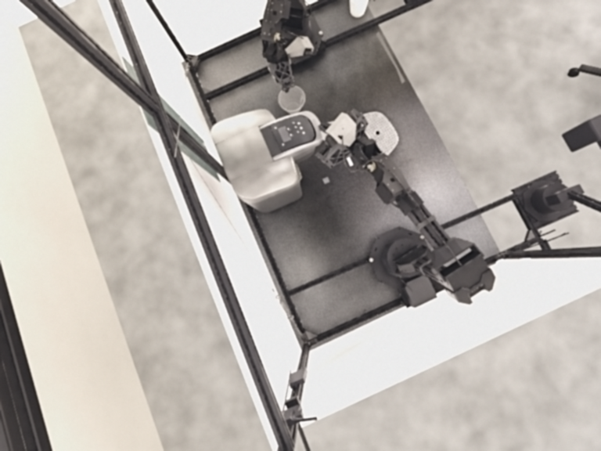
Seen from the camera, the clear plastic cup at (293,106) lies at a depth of 1.25 m.
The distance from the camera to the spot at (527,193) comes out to 1.13 m.
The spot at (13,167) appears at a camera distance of 1.68 m.
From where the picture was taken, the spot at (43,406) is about 1.30 m away.
